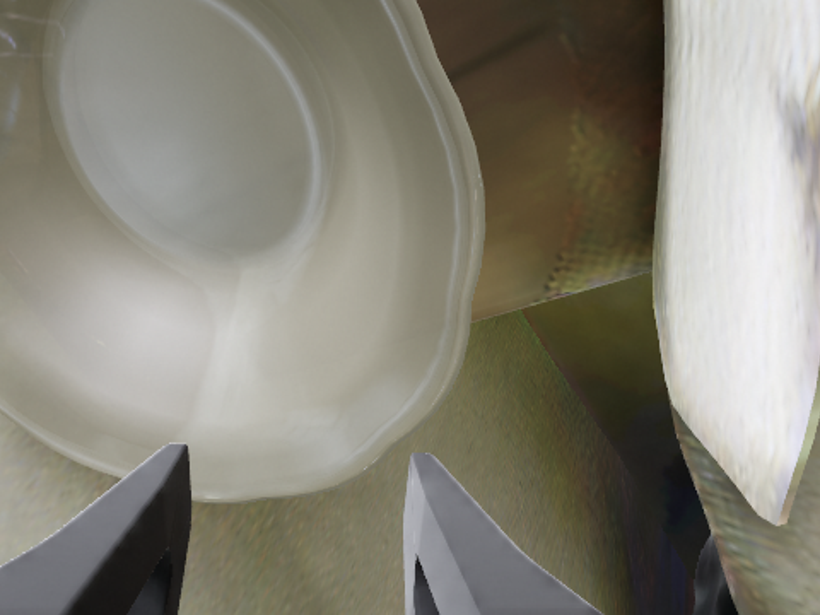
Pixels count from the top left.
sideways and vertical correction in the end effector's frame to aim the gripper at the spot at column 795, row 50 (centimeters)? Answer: Right 8.1 cm; up 5.2 cm.
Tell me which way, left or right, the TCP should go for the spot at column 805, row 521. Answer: Right.
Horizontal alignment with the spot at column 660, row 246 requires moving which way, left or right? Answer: Right.
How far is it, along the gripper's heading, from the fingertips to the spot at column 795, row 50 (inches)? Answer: Approx. 1.7 in.
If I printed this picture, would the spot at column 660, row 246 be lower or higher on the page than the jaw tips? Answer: Higher.
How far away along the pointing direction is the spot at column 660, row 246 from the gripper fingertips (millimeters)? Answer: Approx. 99 mm.
